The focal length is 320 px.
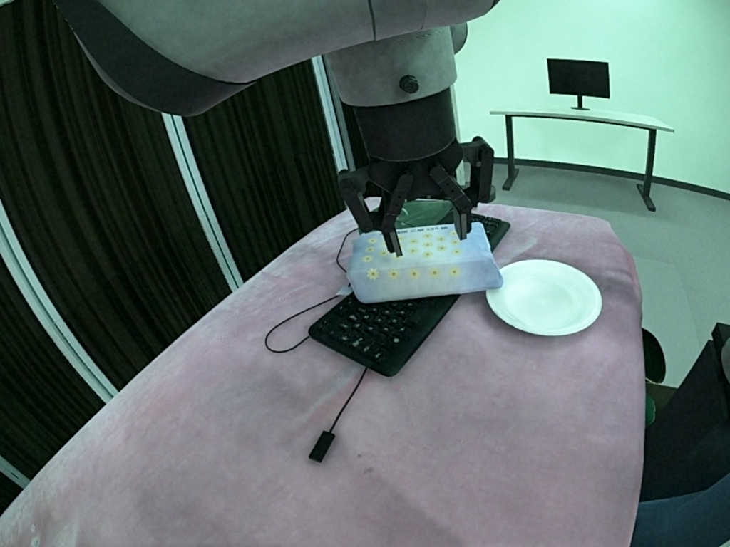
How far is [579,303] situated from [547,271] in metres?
0.084

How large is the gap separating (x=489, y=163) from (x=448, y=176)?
0.135 ft

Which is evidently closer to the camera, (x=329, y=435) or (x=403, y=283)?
(x=329, y=435)

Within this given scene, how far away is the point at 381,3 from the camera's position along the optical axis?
0.078 m

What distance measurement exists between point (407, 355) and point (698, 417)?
45.0cm

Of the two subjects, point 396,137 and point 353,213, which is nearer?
point 396,137

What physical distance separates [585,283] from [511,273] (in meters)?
0.124

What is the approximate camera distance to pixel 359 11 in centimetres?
8.0

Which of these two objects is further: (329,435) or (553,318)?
(553,318)

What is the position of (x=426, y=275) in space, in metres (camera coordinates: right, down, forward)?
(0.088, 0.004, 0.452)

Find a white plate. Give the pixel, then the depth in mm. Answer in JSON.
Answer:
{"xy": [556, 295], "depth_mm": 430}

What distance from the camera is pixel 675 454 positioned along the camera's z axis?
25.9 cm

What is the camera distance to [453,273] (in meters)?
0.445

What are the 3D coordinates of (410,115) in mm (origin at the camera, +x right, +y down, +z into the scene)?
(30, -104, 191)

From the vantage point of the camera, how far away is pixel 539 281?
46.7 cm

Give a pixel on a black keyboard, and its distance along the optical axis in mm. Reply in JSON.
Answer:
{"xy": [376, 337], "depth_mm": 420}

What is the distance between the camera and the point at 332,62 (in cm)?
17.7

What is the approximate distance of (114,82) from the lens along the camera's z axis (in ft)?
0.242

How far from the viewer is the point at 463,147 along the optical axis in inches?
9.72
